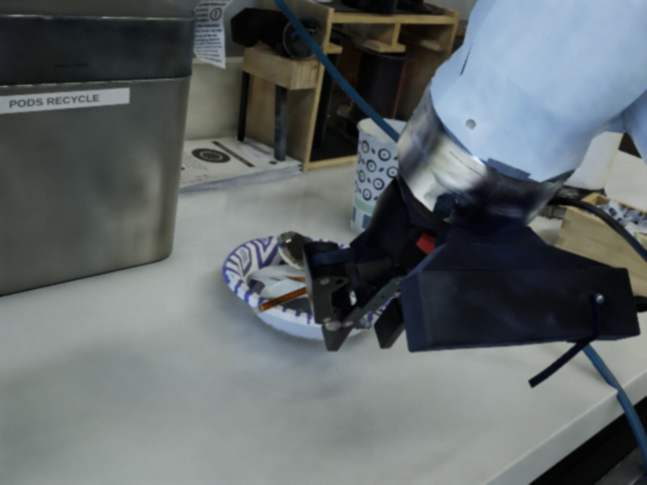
Tell me: the flat printed slab at (240, 157) or the point at (461, 294), which is nearer the camera? Answer in JSON. -> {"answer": "point at (461, 294)"}
What's the depth of the sealed plastic honey straw at (290, 296) in this frame (cm)? Answer in JSON. -> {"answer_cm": 61.1}
Distance of the point at (344, 43) from camera < 49 cm? Answer in JSON. -> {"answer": false}
Hey, which is nearer the camera, the point at (312, 60) or the point at (133, 253)? Answer in JSON. -> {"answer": "point at (133, 253)"}
